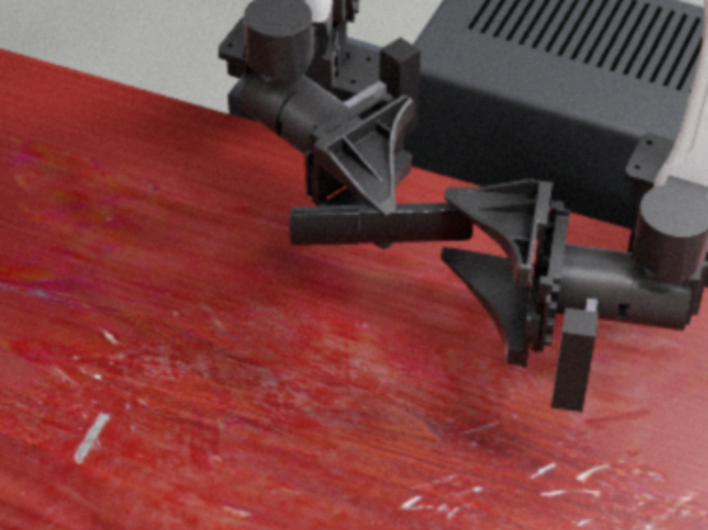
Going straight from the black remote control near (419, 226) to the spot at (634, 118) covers 0.6 m.
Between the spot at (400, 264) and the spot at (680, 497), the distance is 0.4 m.
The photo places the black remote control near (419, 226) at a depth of 1.4 m.
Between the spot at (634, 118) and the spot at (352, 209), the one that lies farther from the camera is the spot at (634, 118).
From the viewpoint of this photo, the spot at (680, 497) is 1.4 m away.
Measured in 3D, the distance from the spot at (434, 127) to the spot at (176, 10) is 1.2 m.
